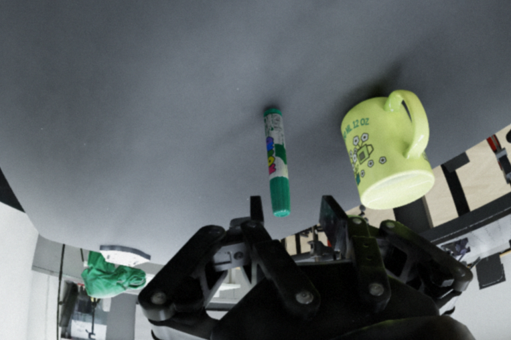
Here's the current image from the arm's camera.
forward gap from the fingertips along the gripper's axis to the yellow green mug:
5.7 cm
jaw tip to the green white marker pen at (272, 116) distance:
11.5 cm
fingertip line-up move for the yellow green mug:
9.5 cm right / 3.5 cm up
